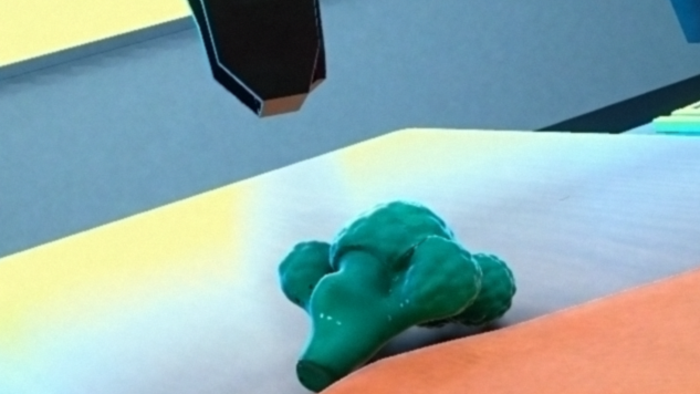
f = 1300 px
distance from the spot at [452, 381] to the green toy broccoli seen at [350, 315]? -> About 3 centimetres.
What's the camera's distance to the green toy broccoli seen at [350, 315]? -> About 29 centimetres.
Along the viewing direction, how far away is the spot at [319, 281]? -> About 30 centimetres.
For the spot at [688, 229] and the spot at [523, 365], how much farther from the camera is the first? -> About 8 centimetres.
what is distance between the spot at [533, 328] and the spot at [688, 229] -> About 8 centimetres.
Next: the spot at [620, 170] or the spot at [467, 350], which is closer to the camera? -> The spot at [467, 350].
